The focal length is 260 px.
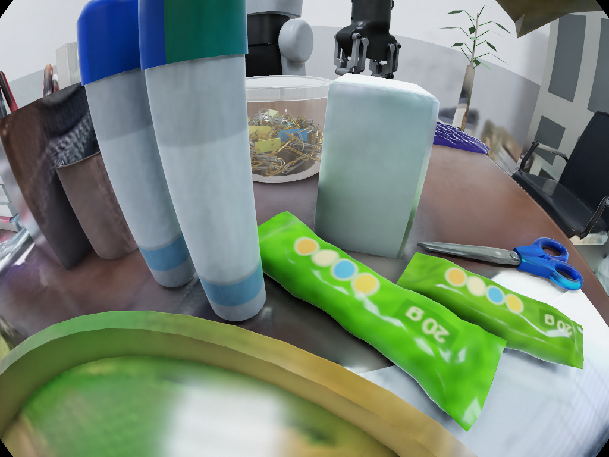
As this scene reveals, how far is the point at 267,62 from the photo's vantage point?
0.626 m

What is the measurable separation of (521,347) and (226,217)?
0.439 ft

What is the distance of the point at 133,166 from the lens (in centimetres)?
7.6

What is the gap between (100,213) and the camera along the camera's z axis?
0.366ft

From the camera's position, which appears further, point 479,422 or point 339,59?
point 339,59

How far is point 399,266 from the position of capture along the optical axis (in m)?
0.137

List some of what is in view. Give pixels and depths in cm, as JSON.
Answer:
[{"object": "purple cloth", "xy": [452, 133], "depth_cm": 35.7}, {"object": "white rectangular container", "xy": [382, 196], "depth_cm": 12.0}, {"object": "green snack bar", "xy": [374, 303], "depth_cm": 9.3}, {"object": "blue scissors", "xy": [530, 259], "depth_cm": 12.7}]

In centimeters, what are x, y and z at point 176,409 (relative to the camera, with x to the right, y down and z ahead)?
(-2.3, 3.2, 3.4)

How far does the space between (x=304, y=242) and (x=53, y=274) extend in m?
0.177

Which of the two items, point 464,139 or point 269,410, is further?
point 464,139

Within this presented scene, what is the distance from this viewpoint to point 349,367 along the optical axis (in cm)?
9.2

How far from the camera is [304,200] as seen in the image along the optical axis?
18.6cm

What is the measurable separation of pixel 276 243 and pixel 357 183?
48 mm

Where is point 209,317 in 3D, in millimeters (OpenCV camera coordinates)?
(-44, 41, 108)

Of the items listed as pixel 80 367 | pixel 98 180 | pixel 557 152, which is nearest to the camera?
pixel 80 367

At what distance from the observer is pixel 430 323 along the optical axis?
0.271 ft

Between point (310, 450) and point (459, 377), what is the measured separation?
67 mm

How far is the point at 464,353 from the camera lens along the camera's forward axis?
2.84 inches
